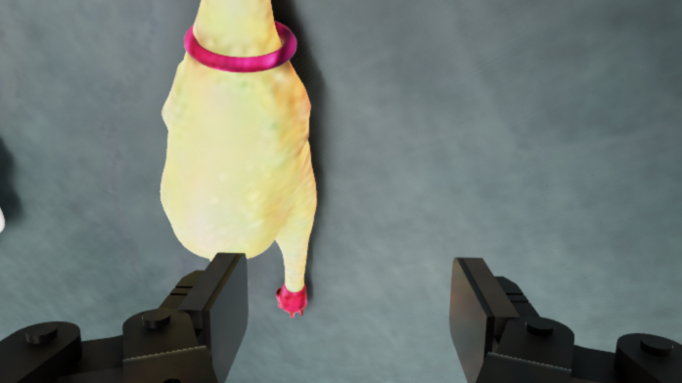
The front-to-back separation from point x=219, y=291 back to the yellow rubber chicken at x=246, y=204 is 14 cm.
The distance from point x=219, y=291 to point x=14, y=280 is 40 cm.
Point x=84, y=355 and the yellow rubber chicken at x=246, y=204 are 16 cm apart.
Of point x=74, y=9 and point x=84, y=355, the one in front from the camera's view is point x=84, y=355.
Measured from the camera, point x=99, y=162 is 35 cm away.
